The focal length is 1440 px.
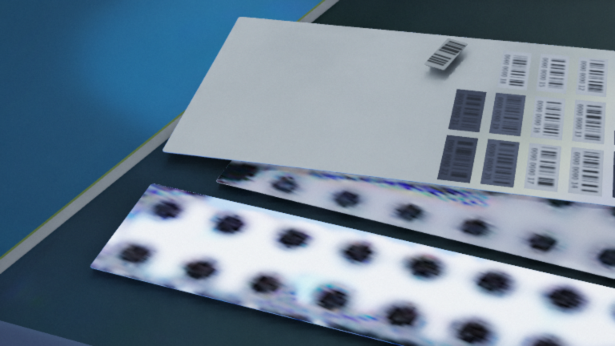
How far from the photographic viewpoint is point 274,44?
0.434 m

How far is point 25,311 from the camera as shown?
34.1cm

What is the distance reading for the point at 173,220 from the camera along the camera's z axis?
364mm

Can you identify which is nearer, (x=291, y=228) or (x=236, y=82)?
(x=291, y=228)

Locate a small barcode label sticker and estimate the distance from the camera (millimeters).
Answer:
(440,58), 420 millimeters

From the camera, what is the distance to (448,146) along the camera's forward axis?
388mm

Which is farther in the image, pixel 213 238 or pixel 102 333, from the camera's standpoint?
pixel 213 238

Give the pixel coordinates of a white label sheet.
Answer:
(567, 136)

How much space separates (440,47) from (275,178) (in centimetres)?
7.8

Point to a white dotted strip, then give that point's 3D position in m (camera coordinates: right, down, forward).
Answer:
(425, 298), at (0.028, 0.030, 0.340)

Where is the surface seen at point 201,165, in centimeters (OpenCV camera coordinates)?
(-2.9, -0.2, 38.7)

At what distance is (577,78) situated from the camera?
418mm

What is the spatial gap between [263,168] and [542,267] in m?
0.079

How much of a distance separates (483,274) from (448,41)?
104 mm

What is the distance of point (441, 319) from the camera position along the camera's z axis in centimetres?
33.4

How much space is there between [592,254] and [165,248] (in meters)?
0.105

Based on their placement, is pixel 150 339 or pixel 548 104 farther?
pixel 548 104

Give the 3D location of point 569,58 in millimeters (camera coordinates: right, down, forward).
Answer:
(78, -34, 428)

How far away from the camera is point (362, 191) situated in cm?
37.3

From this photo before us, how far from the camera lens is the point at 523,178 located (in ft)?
1.232
